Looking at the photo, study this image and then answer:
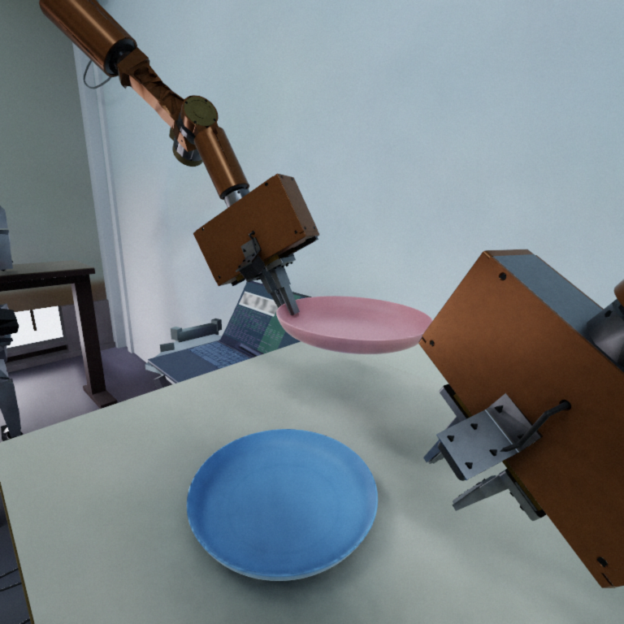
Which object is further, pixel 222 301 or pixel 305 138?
pixel 222 301

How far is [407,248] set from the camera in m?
0.887

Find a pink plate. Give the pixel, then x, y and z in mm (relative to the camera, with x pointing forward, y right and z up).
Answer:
[392, 331], at (459, 104, -26)

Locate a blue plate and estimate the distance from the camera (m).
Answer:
(257, 529), 0.346 m

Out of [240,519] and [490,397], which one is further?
[240,519]

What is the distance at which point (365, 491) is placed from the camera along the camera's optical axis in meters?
0.384

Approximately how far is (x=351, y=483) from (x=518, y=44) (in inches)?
31.68

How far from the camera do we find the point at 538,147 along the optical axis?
0.661m

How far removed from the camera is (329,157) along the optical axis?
39.74 inches

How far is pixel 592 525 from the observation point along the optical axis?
0.169 meters

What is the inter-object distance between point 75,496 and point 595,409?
1.541 ft

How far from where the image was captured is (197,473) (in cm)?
38.2

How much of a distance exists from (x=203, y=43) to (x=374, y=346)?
150.2 centimetres

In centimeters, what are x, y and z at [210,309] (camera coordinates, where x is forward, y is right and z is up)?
(166.2, -47.7, 1.3)

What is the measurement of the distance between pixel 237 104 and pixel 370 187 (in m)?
0.666

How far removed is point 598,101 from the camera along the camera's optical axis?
1.942 ft

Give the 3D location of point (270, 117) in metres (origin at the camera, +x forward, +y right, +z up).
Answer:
(1.151, -0.135, 0.630)

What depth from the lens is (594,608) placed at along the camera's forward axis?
0.953 feet

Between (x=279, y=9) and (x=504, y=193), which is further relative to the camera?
(x=279, y=9)
